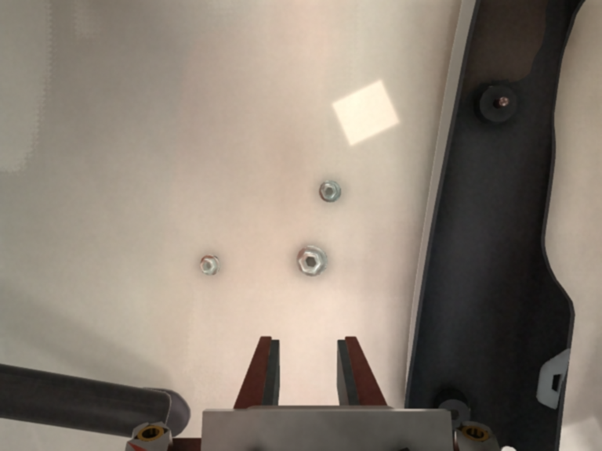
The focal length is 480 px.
- farther target (pixel [386, 204], pixel [27, 286]): pixel [27, 286]
- pixel [215, 403] z distance from camera: 311 millimetres
- pixel [135, 344] camera range: 320 millimetres
